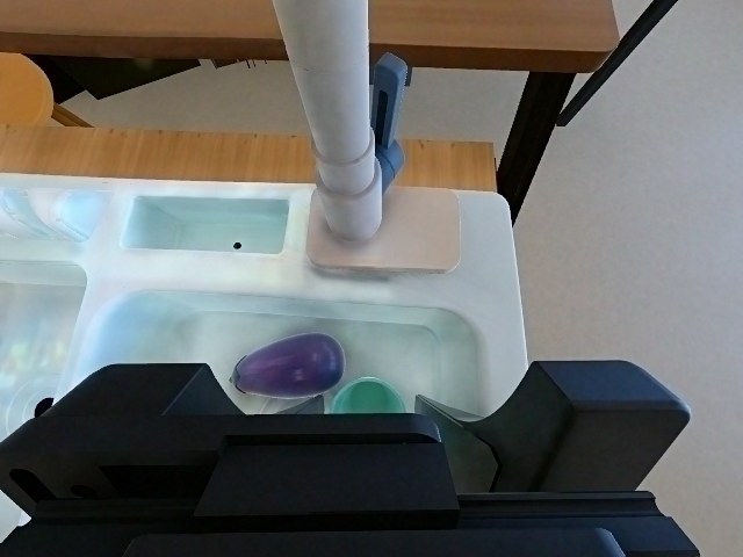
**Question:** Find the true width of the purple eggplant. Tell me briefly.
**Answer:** It's about 0.037 metres across.

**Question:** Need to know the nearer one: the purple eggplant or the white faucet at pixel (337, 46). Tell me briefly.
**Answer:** The white faucet is the nearer one.

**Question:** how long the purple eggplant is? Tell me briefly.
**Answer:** I'd guess 0.076 metres.

